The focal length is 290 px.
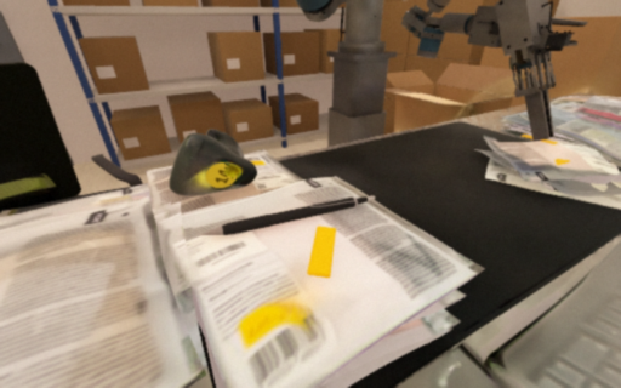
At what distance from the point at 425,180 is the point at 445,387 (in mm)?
316

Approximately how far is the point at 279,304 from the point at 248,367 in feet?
0.115

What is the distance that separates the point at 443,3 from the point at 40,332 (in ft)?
4.059

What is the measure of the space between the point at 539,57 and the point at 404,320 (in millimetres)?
504

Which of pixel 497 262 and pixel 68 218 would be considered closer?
pixel 68 218

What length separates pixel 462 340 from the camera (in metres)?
0.228

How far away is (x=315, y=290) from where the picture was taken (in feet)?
0.560

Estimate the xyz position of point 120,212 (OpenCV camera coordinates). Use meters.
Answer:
(-0.142, 0.014, 0.214)

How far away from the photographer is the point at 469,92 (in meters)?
1.212

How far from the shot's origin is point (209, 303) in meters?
0.161

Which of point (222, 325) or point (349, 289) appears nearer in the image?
point (222, 325)

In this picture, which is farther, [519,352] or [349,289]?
[519,352]

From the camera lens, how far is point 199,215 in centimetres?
24.2

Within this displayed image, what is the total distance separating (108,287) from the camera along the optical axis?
0.143 m

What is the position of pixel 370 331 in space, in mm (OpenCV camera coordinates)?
(32, 74, 153)

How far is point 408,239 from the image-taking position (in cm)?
22.2

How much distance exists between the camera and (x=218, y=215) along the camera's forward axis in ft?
0.799
